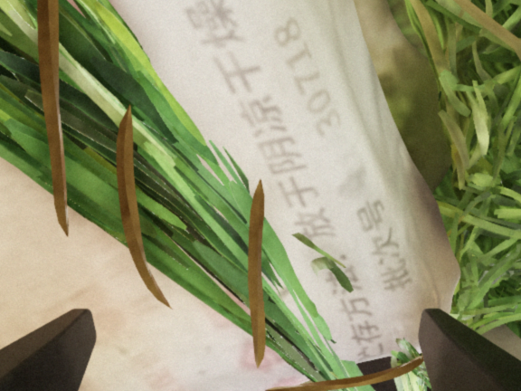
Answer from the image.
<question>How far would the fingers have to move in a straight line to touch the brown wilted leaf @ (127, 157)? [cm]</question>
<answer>6.2 centimetres</answer>
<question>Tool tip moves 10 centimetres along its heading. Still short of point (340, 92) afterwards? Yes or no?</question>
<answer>no</answer>
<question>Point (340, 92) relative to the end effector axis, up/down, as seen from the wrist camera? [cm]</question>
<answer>5.2 centimetres up</answer>
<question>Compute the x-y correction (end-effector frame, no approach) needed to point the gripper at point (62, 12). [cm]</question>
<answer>6.0 centimetres left; 7.8 centimetres up</answer>
